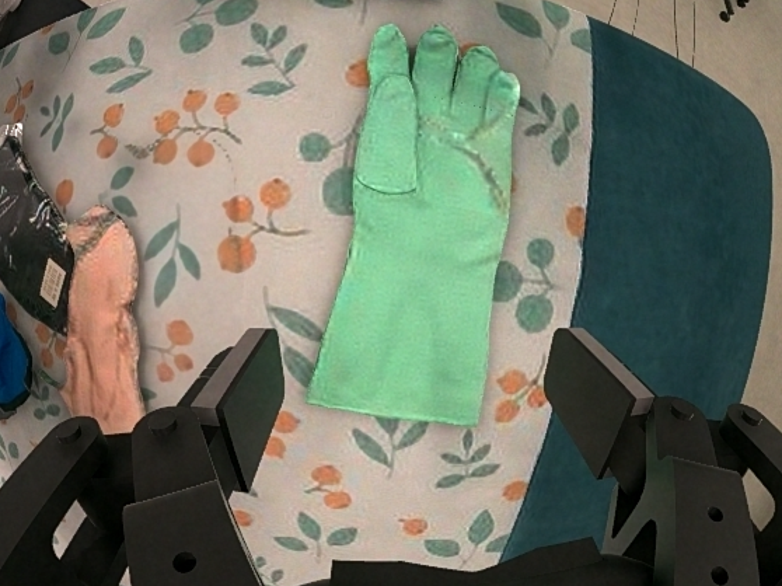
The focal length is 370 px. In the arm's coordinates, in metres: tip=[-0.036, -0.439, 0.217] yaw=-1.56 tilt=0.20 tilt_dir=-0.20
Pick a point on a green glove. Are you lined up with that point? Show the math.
Green glove: pixel (442, 163)
Spot straight below the gripper: (386, 288)
Error right in the image ≈ 0.038 m
Error up in the image ≈ 0.085 m
Image right, in the arm's axes = (cos(yaw), sin(yaw)) = (cos(-1.56), sin(-1.56)) = (0.011, -1.000)
Image up, in the arm's axes = (-sin(yaw), cos(yaw)) = (1.000, 0.011)
Move = error right × image right + error up × image up = 0.038 × (0.011, -1.000) + 0.085 × (1.000, 0.011) = (0.085, -0.037) m
Goal = tip + move = (-0.036, -0.439) + (0.085, -0.037) = (0.049, -0.476) m
Distance to move = √(0.085² + (-0.037)²) = 0.093 m
Lined up (within 0.02 m)? 0.093 ≥ 0.02, so no
